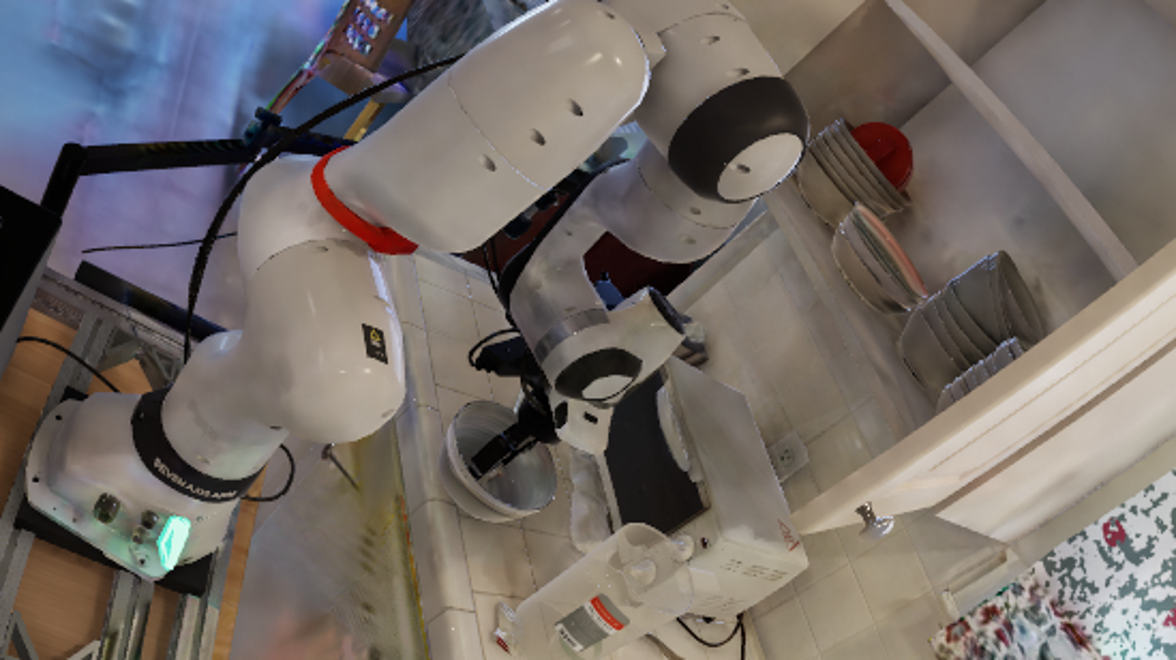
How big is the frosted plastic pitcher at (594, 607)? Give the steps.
Real size: about 23.3 cm
Opposite edges: (522, 653), (680, 553)
Size in the image = sqrt((680 - 522)^2 + (653 - 553)^2) = 187 px
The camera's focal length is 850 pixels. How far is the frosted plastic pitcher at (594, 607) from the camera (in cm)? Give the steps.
Distance from the camera = focal length * real size / size in the image = 850 * 23.3 / 187 = 105.9 cm
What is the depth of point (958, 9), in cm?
121.4
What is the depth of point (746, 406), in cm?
143.5
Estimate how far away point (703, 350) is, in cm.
164.4
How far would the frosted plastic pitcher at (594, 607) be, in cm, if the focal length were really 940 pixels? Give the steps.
Distance from the camera = focal length * real size / size in the image = 940 * 23.3 / 187 = 117.1 cm
